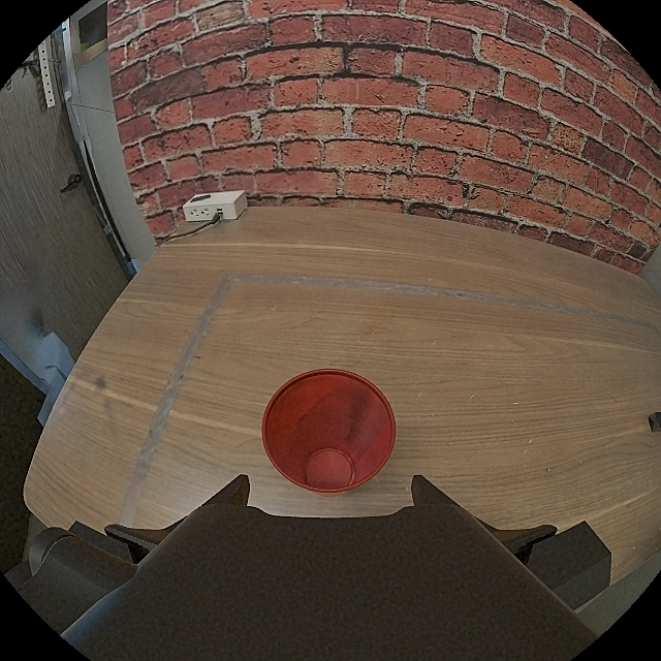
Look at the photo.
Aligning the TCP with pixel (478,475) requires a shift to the right.
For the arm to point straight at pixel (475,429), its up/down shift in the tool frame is 6.2 cm down.
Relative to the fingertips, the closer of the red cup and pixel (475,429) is the red cup.
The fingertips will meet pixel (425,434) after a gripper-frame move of 10.1 cm right, 6.2 cm down and 13.5 cm forward.
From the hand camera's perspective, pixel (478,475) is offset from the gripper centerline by 9.5 cm down.
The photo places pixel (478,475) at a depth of 24.2 cm.
